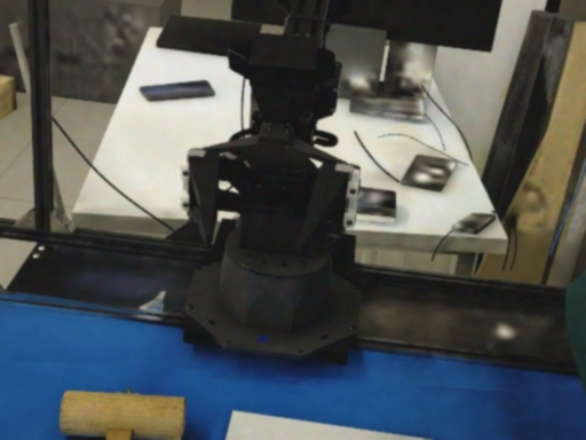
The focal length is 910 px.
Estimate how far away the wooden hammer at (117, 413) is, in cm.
85.9
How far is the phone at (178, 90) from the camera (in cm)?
180.7
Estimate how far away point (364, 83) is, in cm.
179.8
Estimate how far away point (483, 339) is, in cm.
111.0
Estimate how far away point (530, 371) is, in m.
1.04
